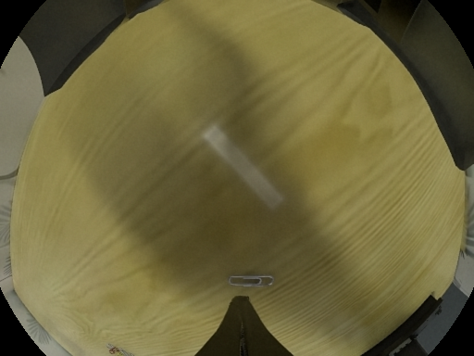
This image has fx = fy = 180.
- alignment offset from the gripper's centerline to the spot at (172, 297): left 4.8 cm, down 2.5 cm
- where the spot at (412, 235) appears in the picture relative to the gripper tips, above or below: above
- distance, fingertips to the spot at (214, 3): 17.4 cm
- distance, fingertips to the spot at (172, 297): 6.0 cm
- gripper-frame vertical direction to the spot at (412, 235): up
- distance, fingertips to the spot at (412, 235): 15.2 cm
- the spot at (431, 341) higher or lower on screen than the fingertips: lower
